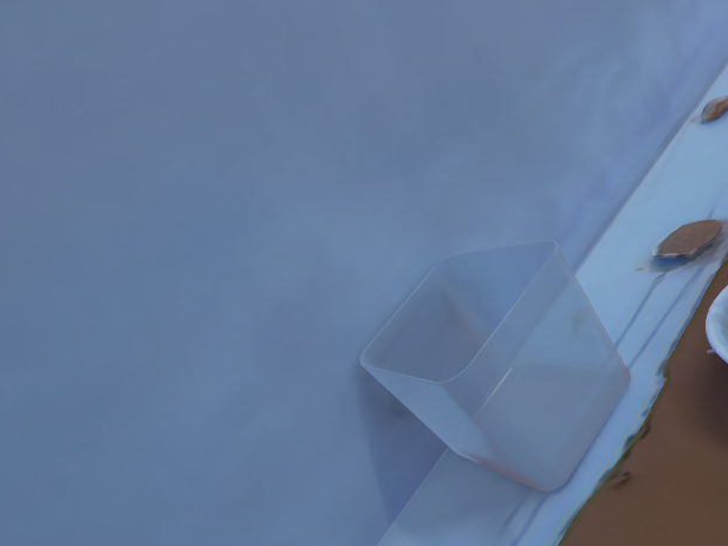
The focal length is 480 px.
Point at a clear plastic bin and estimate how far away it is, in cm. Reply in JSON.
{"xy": [475, 350], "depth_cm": 45.3}
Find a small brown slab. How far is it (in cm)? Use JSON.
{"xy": [689, 233], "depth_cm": 43.5}
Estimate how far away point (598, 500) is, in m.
0.313
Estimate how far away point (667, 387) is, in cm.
34.2
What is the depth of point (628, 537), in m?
0.289
